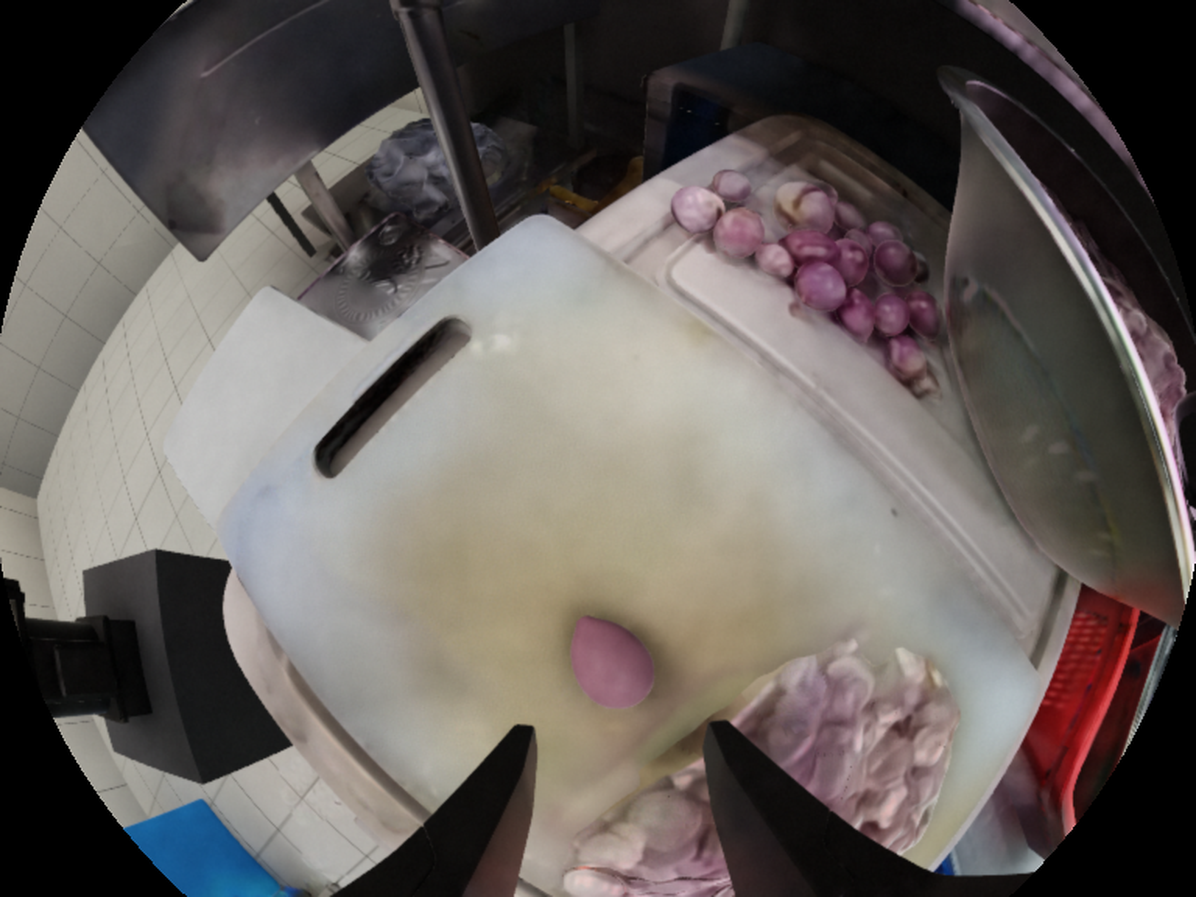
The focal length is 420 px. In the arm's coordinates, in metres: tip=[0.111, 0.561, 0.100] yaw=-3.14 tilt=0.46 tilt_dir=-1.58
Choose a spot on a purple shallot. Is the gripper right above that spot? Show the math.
Purple shallot: at (623, 679)
Where the gripper would land: (615, 704)
Offset right in the image ~ 0.002 m
Offset up in the image ~ 0.008 m
Image right, in the arm's axes = (cos(yaw), sin(yaw)) = (cos(-3.14), sin(-3.14)) = (-1.000, -0.002)
Image up, in the arm's axes = (-sin(yaw), cos(yaw)) = (0.002, -1.000)
Move = offset right * image right + offset up * image up = 0.002 * (-1.000, -0.002) + 0.008 * (0.002, -1.000) = (-0.002, -0.008) m
New position = tip + move = (0.111, 0.561) + (-0.002, -0.008) = (0.109, 0.553) m
Length of the move = sqrt((-0.002)**2 + (-0.008)**2) = 0.008 m
Lined up (within 0.02 m)? 0.008 < 0.02, so yes
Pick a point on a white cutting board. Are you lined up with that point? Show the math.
White cutting board: at (408, 637)
Where the gripper would land: (615, 704)
Offset right in the image ~ -0.069 m
Offset up in the image ~ 0.013 m
Image right, in the arm's axes = (cos(yaw), sin(yaw)) = (cos(-3.14), sin(-3.14)) = (-1.000, -0.002)
Image up, in the arm's axes = (-sin(yaw), cos(yaw)) = (0.002, -1.000)
Move = offset right * image right + offset up * image up = -0.069 * (-1.000, -0.002) + 0.013 * (0.002, -1.000) = (0.069, -0.013) m
New position = tip + move = (0.111, 0.561) + (0.069, -0.013) = (0.180, 0.548) m
Length of the move = sqrt(0.069**2 + (-0.013)**2) = 0.070 m
Lined up (within 0.02 m)? 0.070 >= 0.02, so no
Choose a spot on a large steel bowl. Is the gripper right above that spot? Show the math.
Large steel bowl: at (1059, 338)
Where the gripper would land: (615, 704)
Offset right in the image ~ 0.128 m
Offset up in the image ~ 0.088 m
Image right, in the arm's axes = (cos(yaw), sin(yaw)) = (cos(-3.14), sin(-3.14)) = (-1.000, -0.002)
Image up, in the arm's axes = (-sin(yaw), cos(yaw)) = (0.002, -1.000)
Move = offset right * image right + offset up * image up = 0.128 * (-1.000, -0.002) + 0.088 * (0.002, -1.000) = (-0.128, -0.088) m
New position = tip + move = (0.111, 0.561) + (-0.128, -0.088) = (-0.017, 0.473) m
Length of the move = sqrt((-0.128)**2 + (-0.088)**2) = 0.155 m
Lined up (within 0.02 m)? 0.155 >= 0.02, so no
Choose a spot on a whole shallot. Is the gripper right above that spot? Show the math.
Whole shallot: at (818, 295)
Where the gripper would land: (615, 704)
Offset right in the image ~ 0.094 m
Offset up in the image ~ 0.152 m
Image right, in the arm's axes = (cos(yaw), sin(yaw)) = (cos(-3.14), sin(-3.14)) = (-1.000, -0.002)
Image up, in the arm's axes = (-sin(yaw), cos(yaw)) = (0.002, -1.000)
Move = offset right * image right + offset up * image up = 0.094 * (-1.000, -0.002) + 0.152 * (0.002, -1.000) = (-0.094, -0.152) m
New position = tip + move = (0.111, 0.561) + (-0.094, -0.152) = (0.017, 0.409) m
Length of the move = sqrt((-0.094)**2 + (-0.152)**2) = 0.179 m
Lined up (within 0.02 m)? 0.179 >= 0.02, so no
